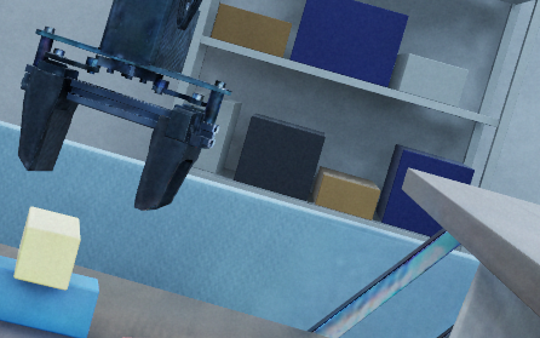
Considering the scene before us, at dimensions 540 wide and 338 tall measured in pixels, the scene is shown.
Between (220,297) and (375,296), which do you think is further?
(220,297)

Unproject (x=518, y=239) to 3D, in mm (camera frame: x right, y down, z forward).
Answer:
(105, 30, 487)

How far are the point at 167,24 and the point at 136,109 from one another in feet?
0.141

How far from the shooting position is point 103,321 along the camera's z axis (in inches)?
26.79

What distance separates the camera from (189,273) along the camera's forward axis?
1.015 m

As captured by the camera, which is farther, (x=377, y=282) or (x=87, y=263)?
(x=87, y=263)

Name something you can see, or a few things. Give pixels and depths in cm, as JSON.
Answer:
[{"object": "yellow block", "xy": [52, 233], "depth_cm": 59.8}]

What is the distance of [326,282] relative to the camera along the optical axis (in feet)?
3.327

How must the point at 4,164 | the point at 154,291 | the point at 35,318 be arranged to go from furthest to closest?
the point at 4,164 → the point at 154,291 → the point at 35,318

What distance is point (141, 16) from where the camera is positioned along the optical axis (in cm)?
52.8

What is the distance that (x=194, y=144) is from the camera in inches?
20.65

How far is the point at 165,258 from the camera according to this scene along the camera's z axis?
3.326 ft

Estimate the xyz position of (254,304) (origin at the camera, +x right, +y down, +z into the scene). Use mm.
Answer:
(-13, 121, 1016)

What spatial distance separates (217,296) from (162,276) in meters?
0.052

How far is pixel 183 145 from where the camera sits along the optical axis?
1.713 ft

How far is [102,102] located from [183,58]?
1.93 inches

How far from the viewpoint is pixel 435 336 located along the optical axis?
101.7cm

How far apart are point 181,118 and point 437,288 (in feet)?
1.784
